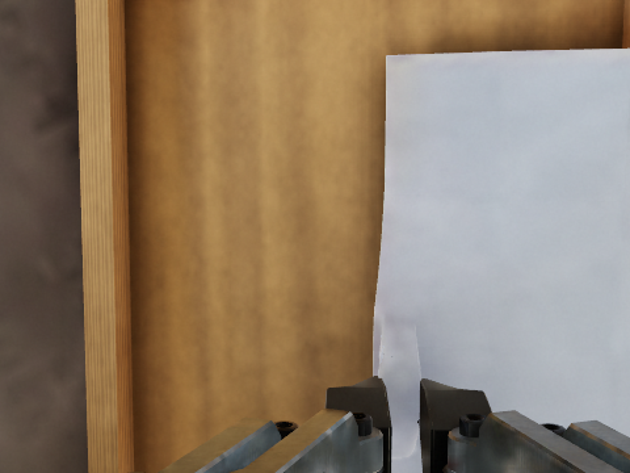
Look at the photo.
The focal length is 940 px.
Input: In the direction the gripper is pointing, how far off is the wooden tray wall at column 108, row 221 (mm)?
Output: 12mm.
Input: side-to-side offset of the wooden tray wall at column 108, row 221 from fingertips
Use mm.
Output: 74mm left.
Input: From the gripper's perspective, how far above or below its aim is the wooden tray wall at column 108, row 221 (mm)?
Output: 40mm up.
